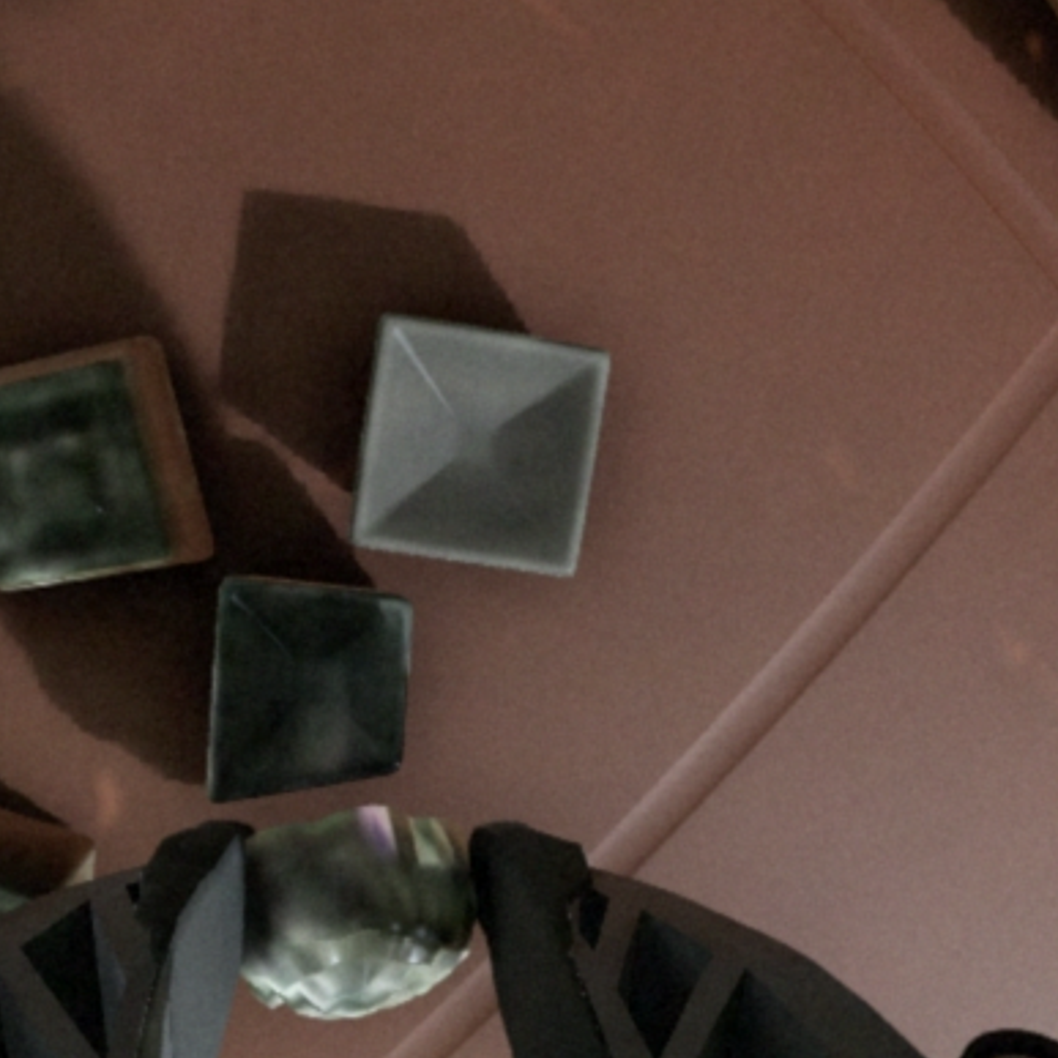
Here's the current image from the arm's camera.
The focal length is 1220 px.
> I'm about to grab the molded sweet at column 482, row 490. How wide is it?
From the image, the width of the molded sweet at column 482, row 490 is estimated at 2.3 cm.
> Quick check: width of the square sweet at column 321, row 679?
The square sweet at column 321, row 679 has a width of 2.0 cm.
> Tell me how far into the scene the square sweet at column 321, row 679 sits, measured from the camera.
The depth at the square sweet at column 321, row 679 is 12.9 cm.
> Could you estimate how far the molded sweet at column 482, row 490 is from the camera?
From where the picture was taken, the molded sweet at column 482, row 490 is about 12.4 cm away.
